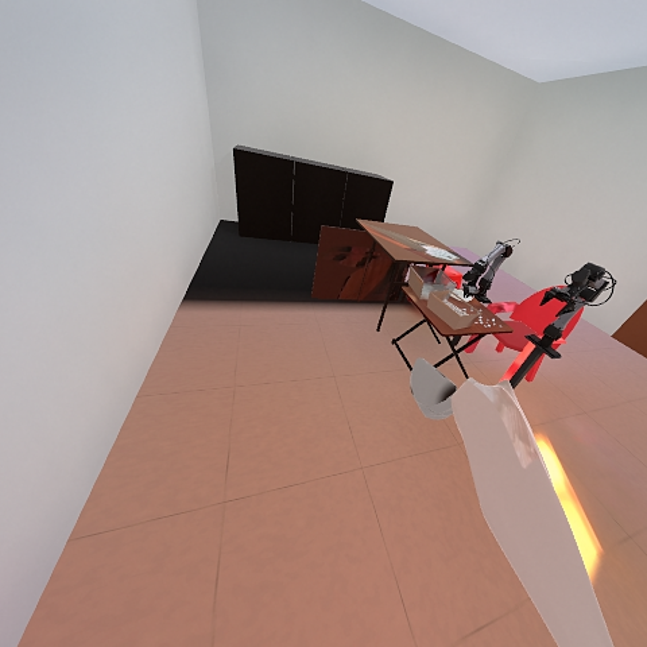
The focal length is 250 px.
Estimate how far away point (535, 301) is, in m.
2.064
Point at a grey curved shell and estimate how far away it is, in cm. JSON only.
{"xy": [436, 399], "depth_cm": 135.7}
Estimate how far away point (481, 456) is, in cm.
101.2
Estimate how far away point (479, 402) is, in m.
1.219
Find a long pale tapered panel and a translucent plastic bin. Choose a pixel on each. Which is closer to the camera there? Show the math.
Long pale tapered panel: pixel (519, 515), depth ≈ 91.8 cm
Translucent plastic bin: pixel (436, 302), depth ≈ 162.0 cm
Compare the depths: 91.8 < 162.0
Answer: long pale tapered panel
